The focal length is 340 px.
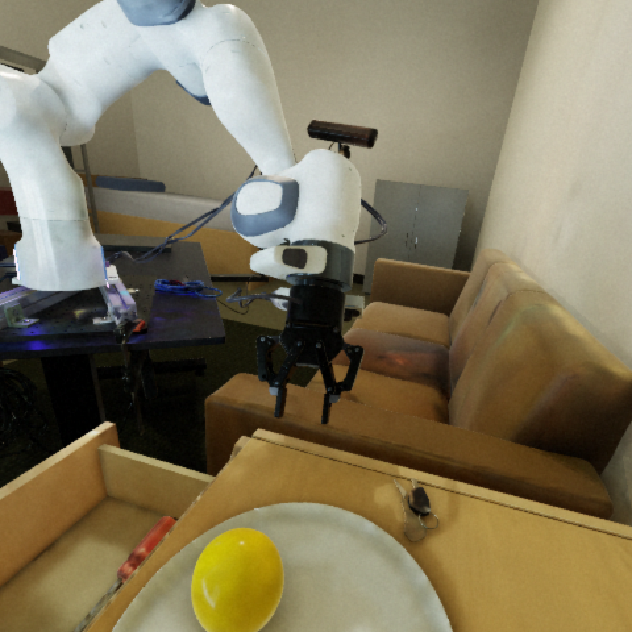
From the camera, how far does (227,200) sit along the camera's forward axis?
2.770 ft

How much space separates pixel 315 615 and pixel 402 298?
1.94 m

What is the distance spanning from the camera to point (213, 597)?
0.25m

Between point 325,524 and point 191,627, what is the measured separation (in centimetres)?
14.0

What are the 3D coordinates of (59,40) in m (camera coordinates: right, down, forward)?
(-0.408, -0.457, 0.668)

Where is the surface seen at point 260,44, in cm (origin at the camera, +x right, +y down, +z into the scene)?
(-7.0, -41.5, 56.6)

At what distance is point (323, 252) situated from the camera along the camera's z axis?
419 millimetres

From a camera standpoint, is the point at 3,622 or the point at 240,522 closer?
the point at 240,522

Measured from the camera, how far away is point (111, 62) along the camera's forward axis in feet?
2.22

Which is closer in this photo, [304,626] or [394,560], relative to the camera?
[304,626]

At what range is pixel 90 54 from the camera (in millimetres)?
667

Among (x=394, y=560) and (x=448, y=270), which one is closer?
(x=394, y=560)

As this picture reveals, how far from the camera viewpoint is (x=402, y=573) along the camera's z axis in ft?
1.01

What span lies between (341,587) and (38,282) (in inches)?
32.21

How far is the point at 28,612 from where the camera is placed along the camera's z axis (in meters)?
0.47

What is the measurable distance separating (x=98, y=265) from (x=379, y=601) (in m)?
0.84

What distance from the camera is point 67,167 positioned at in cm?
76.0

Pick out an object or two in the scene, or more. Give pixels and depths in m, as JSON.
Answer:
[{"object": "keys", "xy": [415, 497], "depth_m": 0.392}, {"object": "red screwdriver", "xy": [163, 523], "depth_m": 0.546}, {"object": "yellow fruit", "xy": [227, 593], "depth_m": 0.253}]
